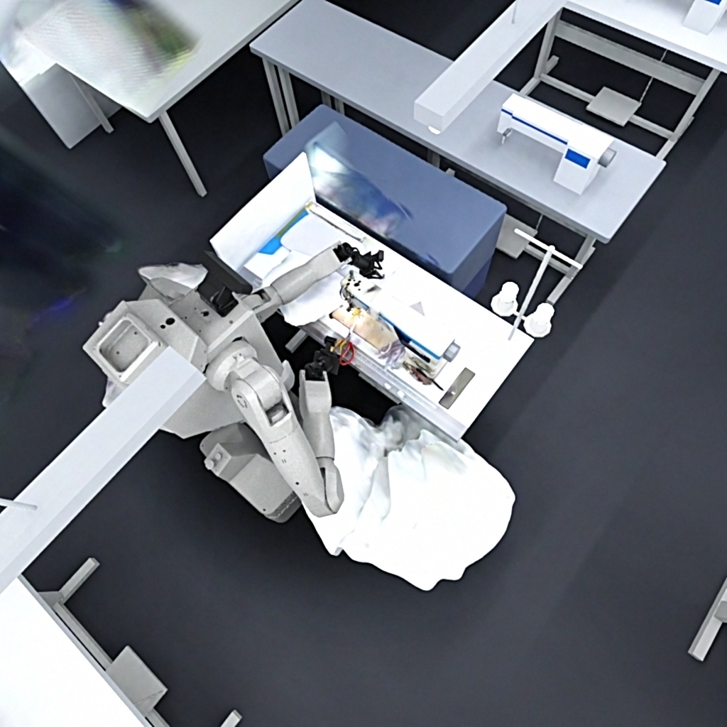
Q: Estimate the camera's range to the spot at [126, 246]. [metres] A rough figure will do. Number only.
A: 3.3
Q: Estimate the camera's range to the spot at [706, 504]. [metres] A rough figure will do. Number only.
A: 2.5
Q: Estimate the camera's range to the spot at [593, 358]. [metres] A rough figure will do. Number only.
A: 2.8
Q: Estimate the camera's range to the spot at [311, 690]. [metres] A rough figure will do. Number only.
A: 2.3
Q: Estimate the camera's range to the spot at [208, 395]. [metres] A rough figure will do. Number only.
A: 1.5
Q: Estimate the camera's range to the spot at [165, 292]. [metres] A rough figure will do. Number only.
A: 1.5
